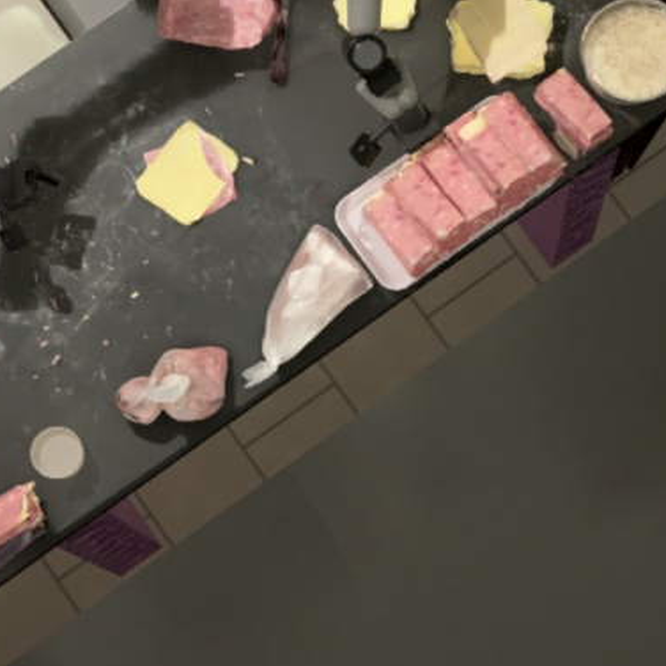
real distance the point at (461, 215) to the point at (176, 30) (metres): 0.6
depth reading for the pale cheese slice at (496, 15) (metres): 4.5
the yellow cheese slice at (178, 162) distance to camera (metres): 4.5
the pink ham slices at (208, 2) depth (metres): 4.5
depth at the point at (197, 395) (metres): 4.4
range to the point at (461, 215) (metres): 4.4
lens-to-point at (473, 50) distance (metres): 4.5
